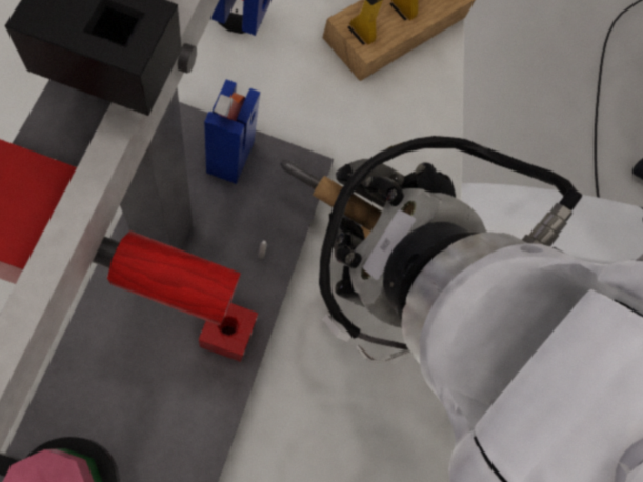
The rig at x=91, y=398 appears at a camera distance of 36 centimetres.
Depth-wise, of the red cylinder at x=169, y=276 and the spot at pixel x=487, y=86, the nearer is the red cylinder at x=169, y=276.
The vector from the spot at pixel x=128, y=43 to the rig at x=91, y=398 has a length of 28 centimetres.
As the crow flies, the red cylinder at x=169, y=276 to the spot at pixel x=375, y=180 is 18 centimetres.
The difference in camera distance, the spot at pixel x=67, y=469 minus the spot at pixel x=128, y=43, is 9 centimetres.
